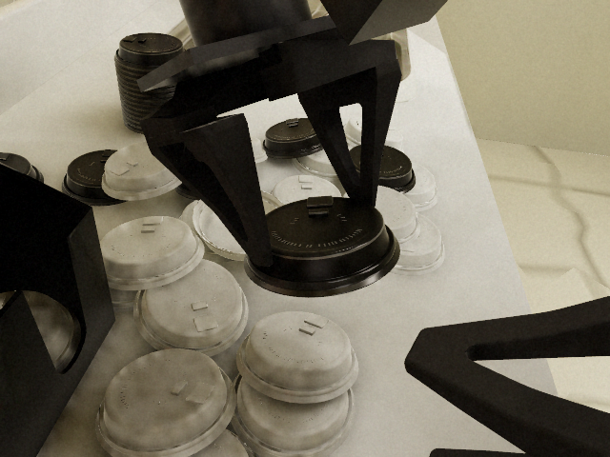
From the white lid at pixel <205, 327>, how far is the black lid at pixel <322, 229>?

About 13.7 centimeters

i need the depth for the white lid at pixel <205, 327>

About 34.2 centimeters

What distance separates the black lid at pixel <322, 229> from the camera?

About 25.4 centimeters

